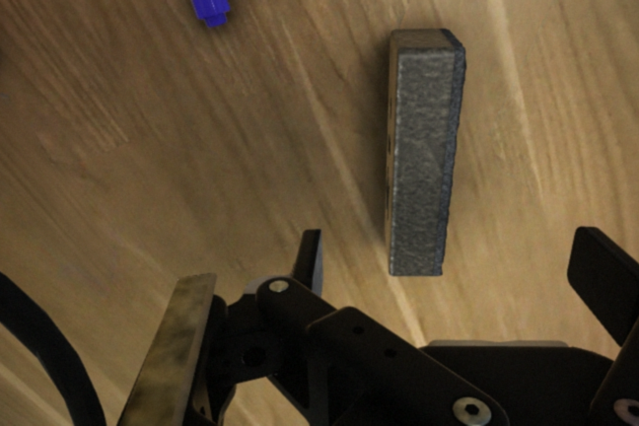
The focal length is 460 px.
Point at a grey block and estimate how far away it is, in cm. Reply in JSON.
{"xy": [429, 130], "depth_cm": 21.1}
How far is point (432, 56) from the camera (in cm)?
19.4
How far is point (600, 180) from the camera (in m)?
0.278
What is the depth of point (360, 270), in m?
0.320
